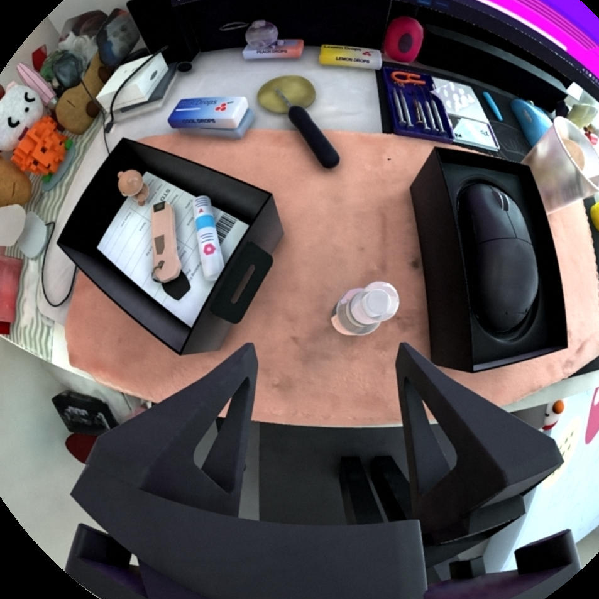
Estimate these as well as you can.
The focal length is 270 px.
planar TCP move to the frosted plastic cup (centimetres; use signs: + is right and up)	23.9, 9.9
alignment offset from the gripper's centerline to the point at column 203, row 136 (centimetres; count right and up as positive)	-14.1, 10.1
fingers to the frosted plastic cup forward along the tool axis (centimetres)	10.8
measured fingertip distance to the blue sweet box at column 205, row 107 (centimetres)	27.6
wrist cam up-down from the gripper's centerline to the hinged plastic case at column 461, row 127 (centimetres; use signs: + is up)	11.9
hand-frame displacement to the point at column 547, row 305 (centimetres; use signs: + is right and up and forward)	19.4, -2.1, 6.4
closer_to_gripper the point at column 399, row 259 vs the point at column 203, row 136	point at column 399, row 259
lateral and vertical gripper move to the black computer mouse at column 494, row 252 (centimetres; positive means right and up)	11.8, 2.1
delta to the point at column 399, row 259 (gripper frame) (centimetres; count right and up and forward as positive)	6.4, -1.4, 12.7
